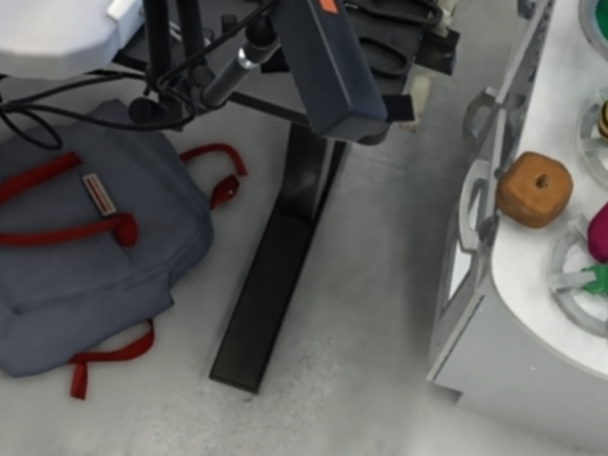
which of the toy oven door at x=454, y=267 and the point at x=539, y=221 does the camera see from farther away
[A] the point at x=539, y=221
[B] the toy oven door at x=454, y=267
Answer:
B
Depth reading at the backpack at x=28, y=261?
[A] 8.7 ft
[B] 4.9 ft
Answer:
B
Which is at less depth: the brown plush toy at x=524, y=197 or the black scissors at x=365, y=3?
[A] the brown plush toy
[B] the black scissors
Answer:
B
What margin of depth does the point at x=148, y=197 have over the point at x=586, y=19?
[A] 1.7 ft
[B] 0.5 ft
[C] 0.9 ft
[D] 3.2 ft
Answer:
C
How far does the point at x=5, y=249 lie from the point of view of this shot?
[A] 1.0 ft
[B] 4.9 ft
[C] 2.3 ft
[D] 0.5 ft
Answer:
B
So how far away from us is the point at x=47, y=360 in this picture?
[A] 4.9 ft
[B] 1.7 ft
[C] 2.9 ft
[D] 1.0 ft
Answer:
A
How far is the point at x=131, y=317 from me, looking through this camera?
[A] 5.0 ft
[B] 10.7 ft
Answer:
A
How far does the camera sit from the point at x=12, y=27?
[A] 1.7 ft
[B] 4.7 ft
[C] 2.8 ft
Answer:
C
